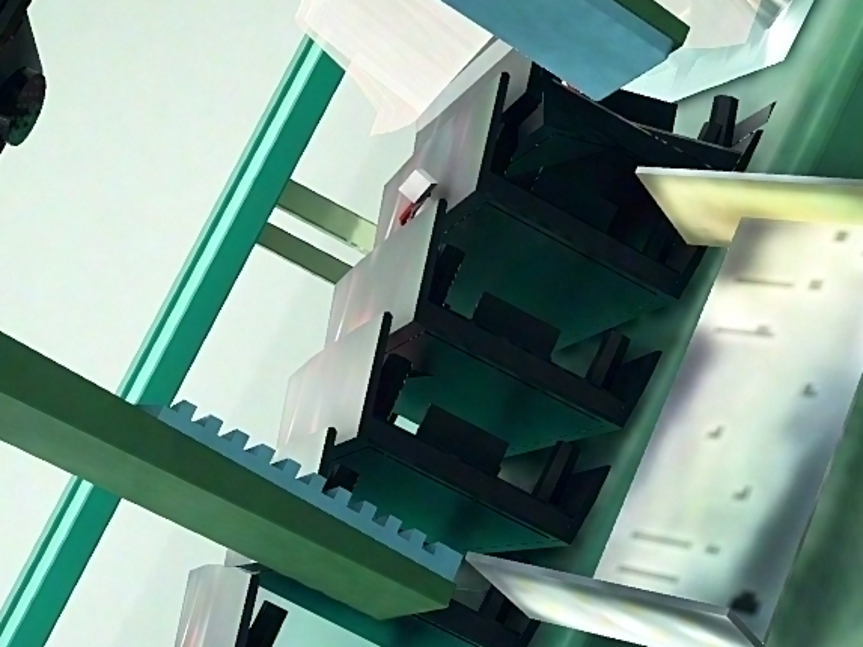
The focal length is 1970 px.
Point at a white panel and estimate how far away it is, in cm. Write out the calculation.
Location: (701, 509)
Endpoints: (617, 639), (785, 174)
Apparent size = √((785 - 617)² + (639 - 174)²) = 494 px
Real size ≈ 7.3 cm
Depth = focal length · real size / apparent size = 1970 · 7.3 / 494 = 29.1 cm
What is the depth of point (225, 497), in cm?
25.5
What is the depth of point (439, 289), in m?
0.336
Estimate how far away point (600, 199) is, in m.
0.341
